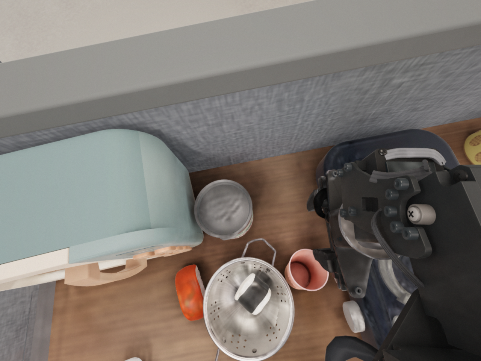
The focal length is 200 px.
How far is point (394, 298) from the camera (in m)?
0.210
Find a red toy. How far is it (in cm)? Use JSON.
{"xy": [188, 293], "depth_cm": 23.6}
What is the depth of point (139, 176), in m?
0.161
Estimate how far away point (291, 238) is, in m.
0.275
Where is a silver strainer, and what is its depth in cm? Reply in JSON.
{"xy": [257, 336], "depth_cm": 22.8}
